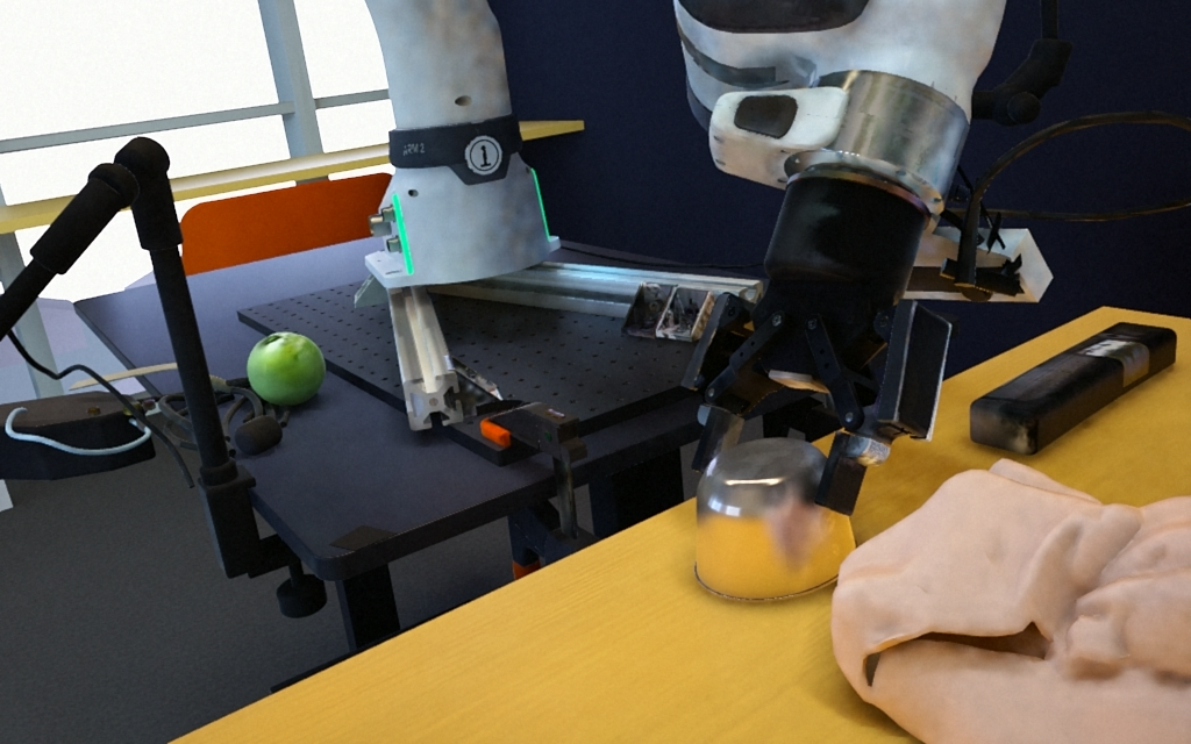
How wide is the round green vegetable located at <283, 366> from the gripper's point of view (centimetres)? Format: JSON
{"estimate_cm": 6.2}
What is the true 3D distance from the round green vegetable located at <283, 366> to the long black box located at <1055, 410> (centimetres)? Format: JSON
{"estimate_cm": 57.8}
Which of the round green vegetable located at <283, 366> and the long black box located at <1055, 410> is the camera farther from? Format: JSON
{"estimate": "round green vegetable"}
